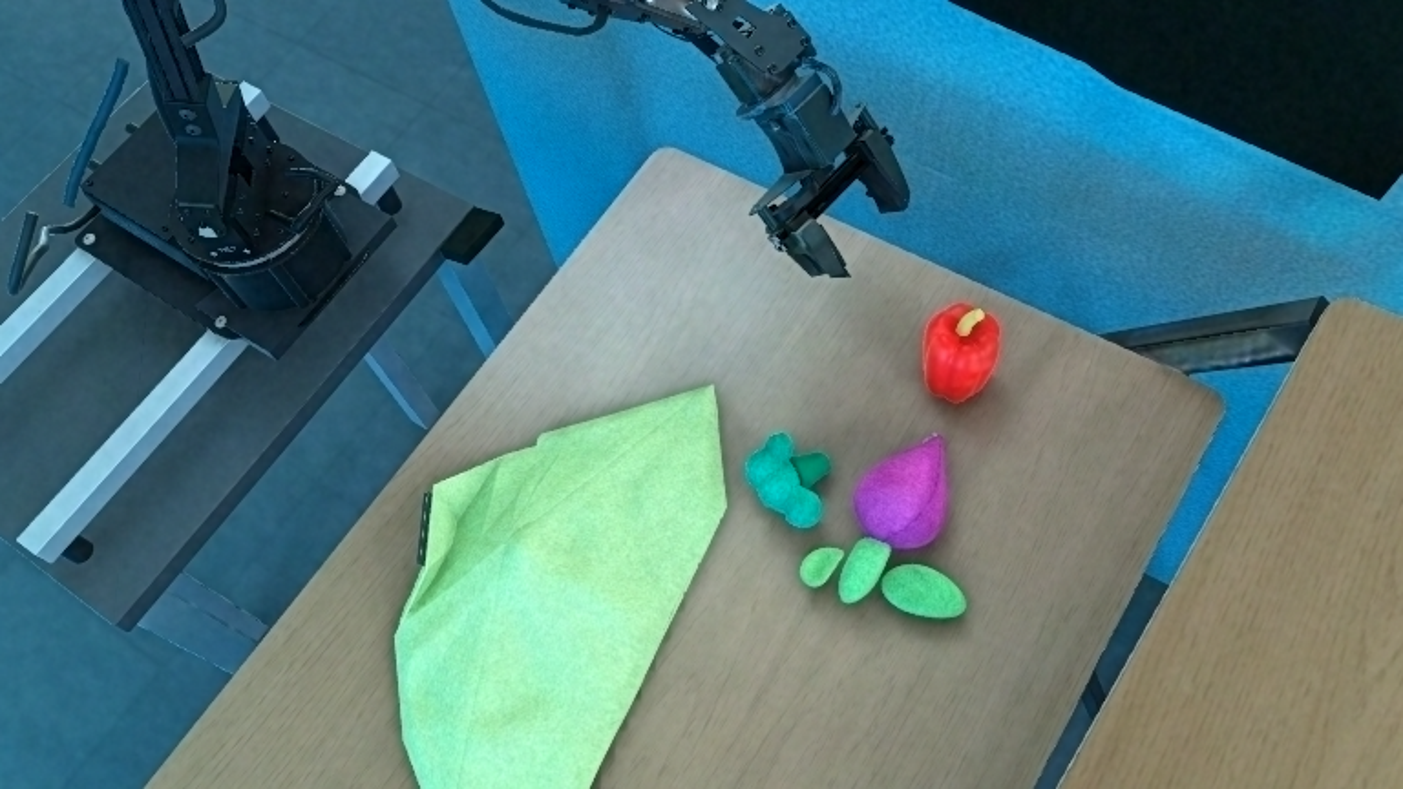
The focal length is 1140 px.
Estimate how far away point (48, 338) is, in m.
0.894
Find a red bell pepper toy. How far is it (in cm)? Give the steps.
Location: (974, 346)
Edge pixels: (960, 303), (960, 401)
Span in pixels = 401 − 303 = 98 px
Real span ≈ 6.3 cm
Depth = focal length × real span ÷ span in pixels = 1140 × 6.3 ÷ 98 = 73.3 cm
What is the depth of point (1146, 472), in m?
0.697
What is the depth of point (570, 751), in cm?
64.3
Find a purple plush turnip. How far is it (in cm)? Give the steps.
Location: (886, 515)
Edge pixels: (855, 511), (942, 526)
Span in pixels = √((942 − 855)² + (526 − 511)²) = 88 px
Real span ≈ 5.1 cm
Depth = focal length × real span ÷ span in pixels = 1140 × 5.1 ÷ 88 = 66.1 cm
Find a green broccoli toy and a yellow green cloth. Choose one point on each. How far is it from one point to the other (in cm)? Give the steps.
Green broccoli toy: pixel (768, 473), depth ≈ 68.9 cm
Yellow green cloth: pixel (569, 621), depth ≈ 66.6 cm
Difference in the image plane ≈ 14.5 cm
Depth difference = 68.9 − 66.6 = 2.3 cm
Distance = √(difference in the image plane² + depth difference²) = √(14.5² + 2.3²) = 14.7 cm
